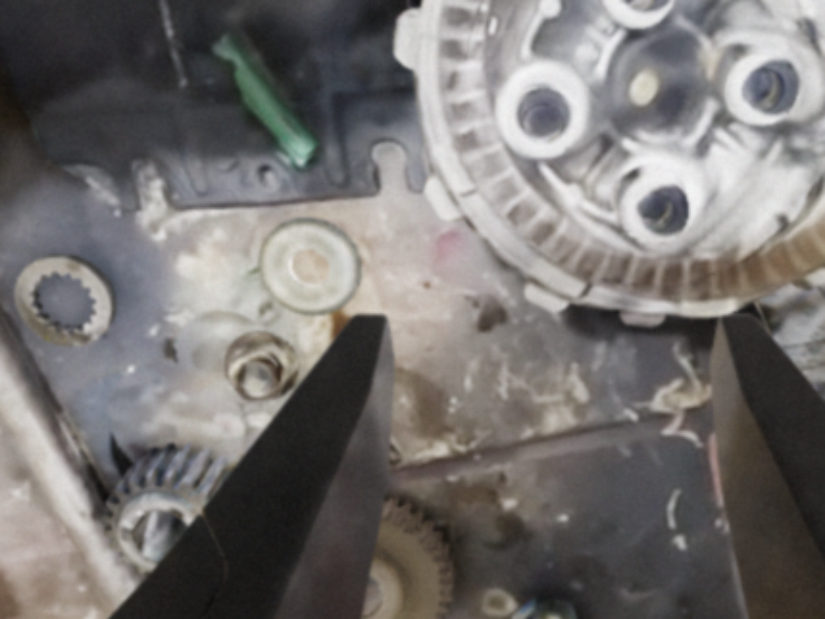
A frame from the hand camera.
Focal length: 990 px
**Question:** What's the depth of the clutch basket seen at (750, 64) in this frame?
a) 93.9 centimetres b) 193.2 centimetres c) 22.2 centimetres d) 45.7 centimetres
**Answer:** c

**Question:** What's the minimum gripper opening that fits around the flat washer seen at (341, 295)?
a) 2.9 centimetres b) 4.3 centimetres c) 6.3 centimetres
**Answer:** a

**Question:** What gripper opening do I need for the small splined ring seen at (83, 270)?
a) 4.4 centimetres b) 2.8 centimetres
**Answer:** b

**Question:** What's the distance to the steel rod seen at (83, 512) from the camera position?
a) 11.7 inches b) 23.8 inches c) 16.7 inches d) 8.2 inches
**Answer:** a

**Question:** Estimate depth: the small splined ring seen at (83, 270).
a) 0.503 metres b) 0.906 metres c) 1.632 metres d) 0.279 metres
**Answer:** d

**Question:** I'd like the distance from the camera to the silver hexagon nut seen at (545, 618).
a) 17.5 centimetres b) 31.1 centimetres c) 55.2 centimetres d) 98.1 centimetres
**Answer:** b

